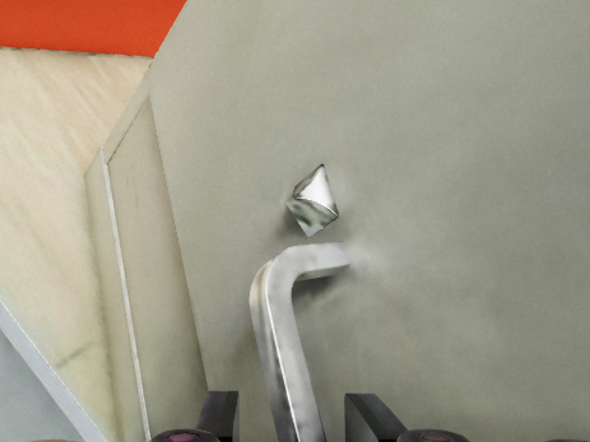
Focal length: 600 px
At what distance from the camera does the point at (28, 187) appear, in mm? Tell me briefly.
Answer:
Maybe 360 mm.
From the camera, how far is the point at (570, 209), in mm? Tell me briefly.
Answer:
116 mm from the camera.
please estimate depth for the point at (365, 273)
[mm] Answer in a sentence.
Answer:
The camera is 160 mm from the point at (365, 273).
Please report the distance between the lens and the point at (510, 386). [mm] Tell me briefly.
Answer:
Somewhere near 126 mm.
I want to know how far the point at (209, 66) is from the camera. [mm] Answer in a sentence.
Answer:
It's 229 mm away.
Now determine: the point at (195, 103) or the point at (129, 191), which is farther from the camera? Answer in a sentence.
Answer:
That's the point at (129, 191).
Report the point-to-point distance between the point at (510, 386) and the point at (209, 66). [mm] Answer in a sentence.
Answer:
My estimate is 158 mm.
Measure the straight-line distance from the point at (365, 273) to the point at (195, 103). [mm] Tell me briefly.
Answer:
115 mm
